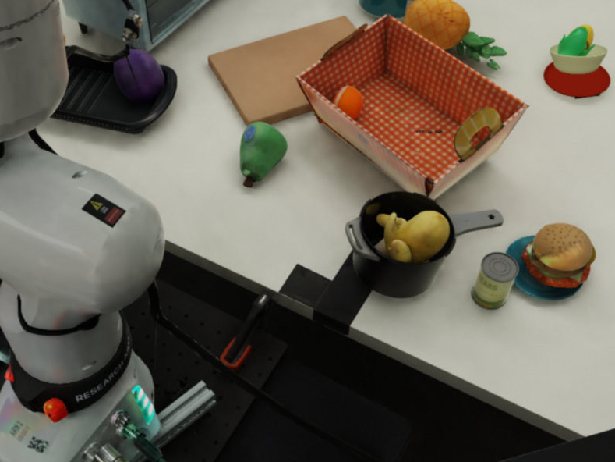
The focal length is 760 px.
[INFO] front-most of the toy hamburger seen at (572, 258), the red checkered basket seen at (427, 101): the toy hamburger
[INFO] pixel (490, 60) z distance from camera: 1224 mm
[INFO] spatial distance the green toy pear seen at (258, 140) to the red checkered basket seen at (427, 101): 275 mm
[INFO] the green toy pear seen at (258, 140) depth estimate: 1055 mm
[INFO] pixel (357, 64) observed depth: 1144 mm
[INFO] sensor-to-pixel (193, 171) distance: 1094 mm
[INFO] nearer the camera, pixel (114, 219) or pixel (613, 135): pixel (114, 219)
